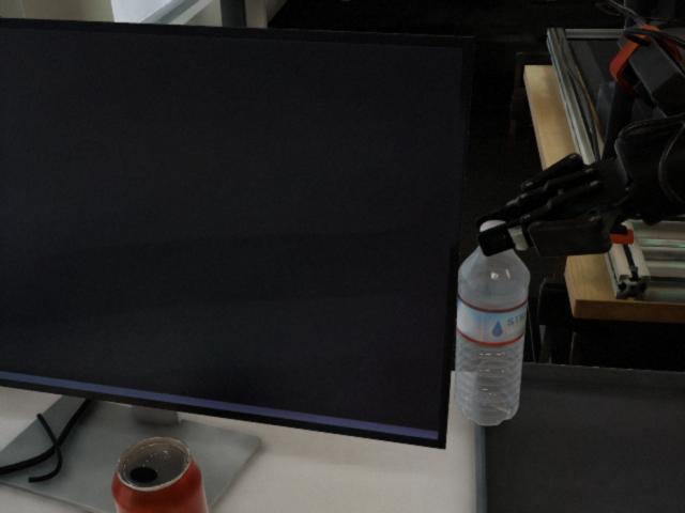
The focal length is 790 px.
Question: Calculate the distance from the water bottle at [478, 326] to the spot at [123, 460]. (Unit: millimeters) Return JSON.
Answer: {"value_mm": 310}

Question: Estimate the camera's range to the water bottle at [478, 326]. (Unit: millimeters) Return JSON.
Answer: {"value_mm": 680}

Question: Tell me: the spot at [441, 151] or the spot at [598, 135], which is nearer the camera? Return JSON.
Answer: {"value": "spot at [441, 151]"}

